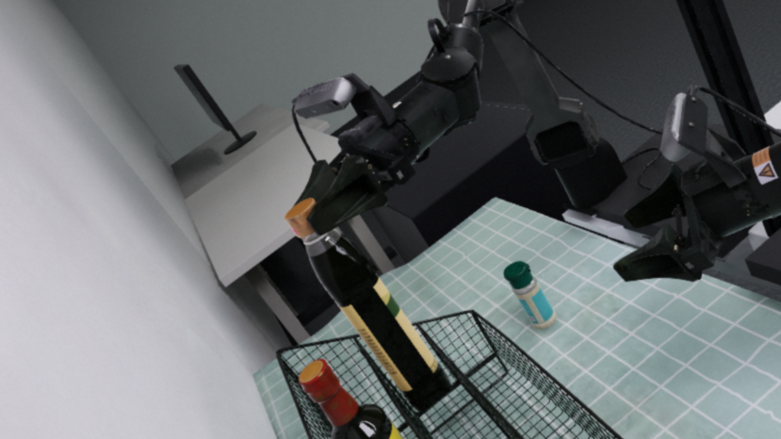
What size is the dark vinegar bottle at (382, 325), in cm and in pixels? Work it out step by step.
True size: about 24.6 cm
Opposite edges: (295, 205), (438, 401)
Size in pixels = sqrt((438 - 295)^2 + (401 - 205)^2) = 243 px
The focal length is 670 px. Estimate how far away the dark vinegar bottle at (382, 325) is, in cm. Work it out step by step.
Depth = focal length * true size / size in pixels = 670 * 24.6 / 243 = 67.8 cm
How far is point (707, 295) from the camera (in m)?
0.847
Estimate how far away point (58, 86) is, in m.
1.642
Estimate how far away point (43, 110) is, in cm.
119.1
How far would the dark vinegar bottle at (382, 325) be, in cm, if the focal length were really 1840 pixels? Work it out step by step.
Depth = focal length * true size / size in pixels = 1840 * 24.6 / 243 = 186.3 cm
